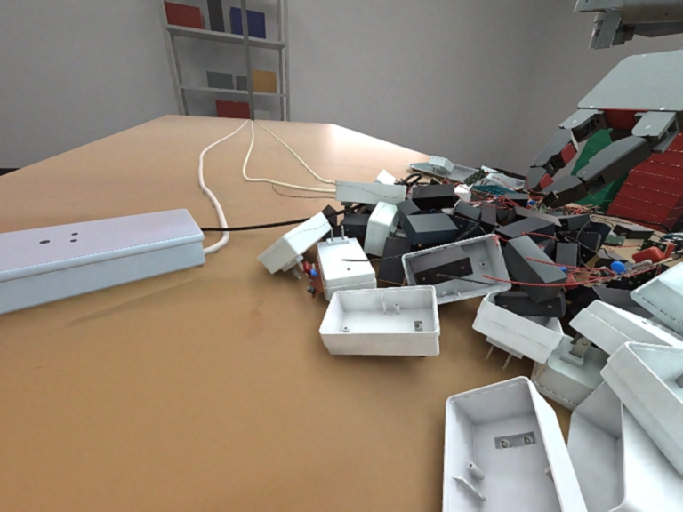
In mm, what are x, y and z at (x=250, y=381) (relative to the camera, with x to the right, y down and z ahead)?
(-64, 88, 187)

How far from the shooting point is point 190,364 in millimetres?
196

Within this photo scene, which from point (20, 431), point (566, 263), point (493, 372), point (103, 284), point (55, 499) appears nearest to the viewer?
point (55, 499)

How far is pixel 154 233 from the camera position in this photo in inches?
10.86

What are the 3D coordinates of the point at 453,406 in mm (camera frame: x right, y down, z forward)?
(70, 95, 169)

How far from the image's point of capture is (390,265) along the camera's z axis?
0.947ft

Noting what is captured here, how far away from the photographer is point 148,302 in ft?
0.81

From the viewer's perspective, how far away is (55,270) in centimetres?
22.6

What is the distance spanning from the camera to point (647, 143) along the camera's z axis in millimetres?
414

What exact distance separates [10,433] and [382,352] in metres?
0.22

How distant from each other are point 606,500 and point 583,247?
0.27 meters

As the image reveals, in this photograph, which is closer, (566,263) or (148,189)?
(566,263)

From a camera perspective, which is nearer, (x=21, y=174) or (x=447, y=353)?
(x=447, y=353)

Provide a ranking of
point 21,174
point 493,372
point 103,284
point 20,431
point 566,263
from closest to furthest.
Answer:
point 20,431 < point 493,372 < point 103,284 < point 566,263 < point 21,174

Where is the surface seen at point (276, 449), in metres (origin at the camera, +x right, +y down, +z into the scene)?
(-0.037, 0.110, 0.153)

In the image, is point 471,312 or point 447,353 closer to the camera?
point 447,353

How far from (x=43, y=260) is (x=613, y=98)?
0.83m

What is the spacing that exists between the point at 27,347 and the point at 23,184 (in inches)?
19.20

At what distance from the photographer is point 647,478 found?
0.357 ft

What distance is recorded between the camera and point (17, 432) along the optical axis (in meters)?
0.15

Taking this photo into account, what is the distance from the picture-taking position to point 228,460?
5.78 inches

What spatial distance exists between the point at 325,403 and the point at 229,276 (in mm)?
176

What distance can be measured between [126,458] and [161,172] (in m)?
0.63
